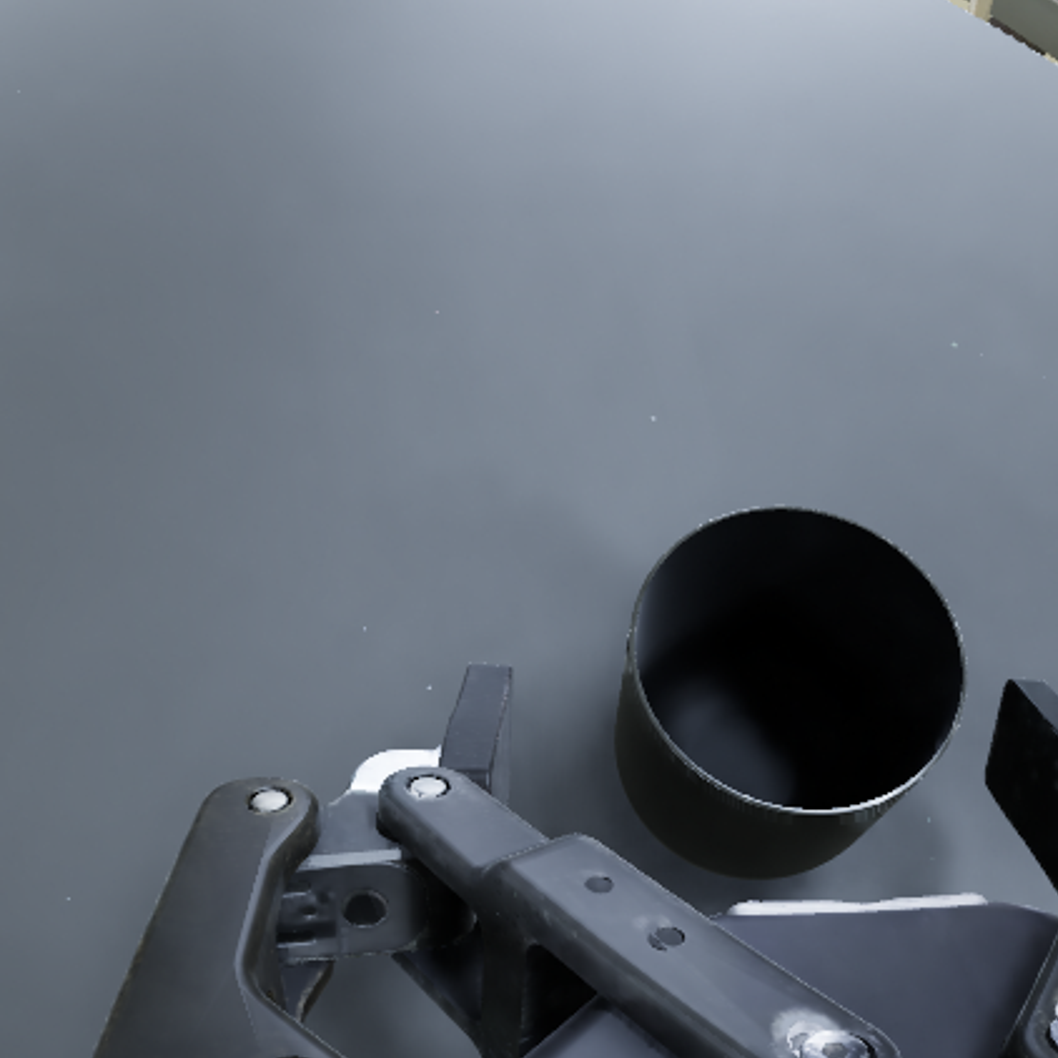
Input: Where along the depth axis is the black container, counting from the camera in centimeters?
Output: 18.3 cm.
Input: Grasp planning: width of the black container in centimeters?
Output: 6.1 cm.
